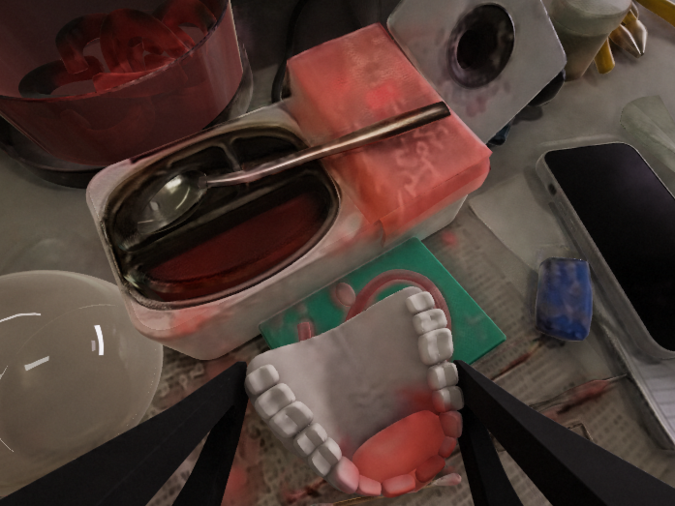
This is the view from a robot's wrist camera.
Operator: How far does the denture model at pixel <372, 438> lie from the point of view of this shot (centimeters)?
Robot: 9.4
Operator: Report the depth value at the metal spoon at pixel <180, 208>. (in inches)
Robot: 6.8
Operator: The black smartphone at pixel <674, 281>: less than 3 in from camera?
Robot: no
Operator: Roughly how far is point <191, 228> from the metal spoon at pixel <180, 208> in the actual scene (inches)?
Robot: 1.0
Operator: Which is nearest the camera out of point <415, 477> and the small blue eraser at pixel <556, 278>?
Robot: point <415, 477>
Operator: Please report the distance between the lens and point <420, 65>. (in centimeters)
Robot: 19.8
